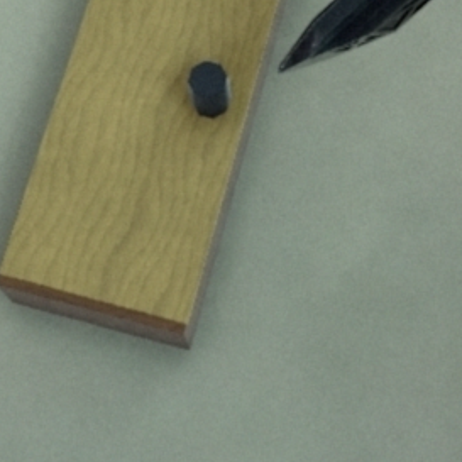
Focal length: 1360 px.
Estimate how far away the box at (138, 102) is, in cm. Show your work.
Physical size ≈ 7.5 cm
Edges: (62, 81), (250, 133)
Apparent size = √((250 - 62)² + (133 - 81)²) = 195 px
Distance = focal length × physical size / apparent size = 1360 × 7.5 / 195 = 52.3 cm
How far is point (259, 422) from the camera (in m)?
0.50
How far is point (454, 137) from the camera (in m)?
0.54
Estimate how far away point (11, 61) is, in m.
0.56
